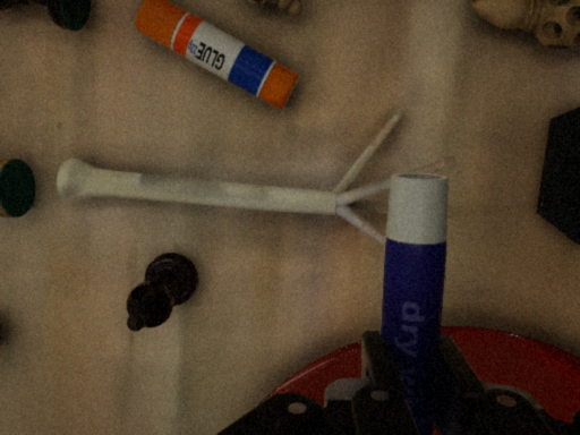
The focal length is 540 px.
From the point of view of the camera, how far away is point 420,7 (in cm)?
26.7

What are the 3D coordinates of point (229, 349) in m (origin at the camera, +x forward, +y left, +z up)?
(0.302, 0.034, -0.074)

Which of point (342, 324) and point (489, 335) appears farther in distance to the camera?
point (342, 324)

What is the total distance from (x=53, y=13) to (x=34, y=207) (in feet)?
0.34

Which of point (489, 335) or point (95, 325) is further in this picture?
point (95, 325)

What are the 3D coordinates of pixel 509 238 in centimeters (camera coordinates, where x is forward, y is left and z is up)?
(28.6, -11.7, -1.1)

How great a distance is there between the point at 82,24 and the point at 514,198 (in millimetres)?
238

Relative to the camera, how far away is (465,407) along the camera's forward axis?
126 mm

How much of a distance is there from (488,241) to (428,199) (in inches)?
6.43

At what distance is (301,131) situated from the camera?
279 millimetres

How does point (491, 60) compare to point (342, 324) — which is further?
point (342, 324)

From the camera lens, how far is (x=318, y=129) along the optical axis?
27.9 centimetres

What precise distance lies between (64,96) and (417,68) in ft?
0.60

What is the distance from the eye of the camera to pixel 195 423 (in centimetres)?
31.1

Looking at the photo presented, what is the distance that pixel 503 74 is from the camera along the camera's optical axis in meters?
0.27

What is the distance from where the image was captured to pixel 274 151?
0.28 m

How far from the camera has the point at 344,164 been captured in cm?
28.2
